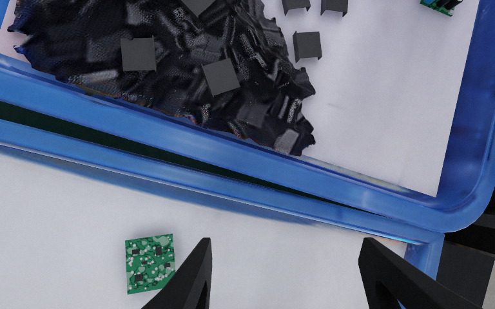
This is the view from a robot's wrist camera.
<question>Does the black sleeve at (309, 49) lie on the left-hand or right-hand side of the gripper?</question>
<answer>right</answer>
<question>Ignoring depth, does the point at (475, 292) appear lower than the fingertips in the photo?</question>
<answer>yes</answer>
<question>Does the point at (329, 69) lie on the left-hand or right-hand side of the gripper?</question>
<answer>right</answer>
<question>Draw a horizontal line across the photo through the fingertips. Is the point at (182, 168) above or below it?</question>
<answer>above</answer>
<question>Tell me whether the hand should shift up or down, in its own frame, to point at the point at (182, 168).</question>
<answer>down</answer>
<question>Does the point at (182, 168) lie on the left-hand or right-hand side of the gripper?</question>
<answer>left</answer>
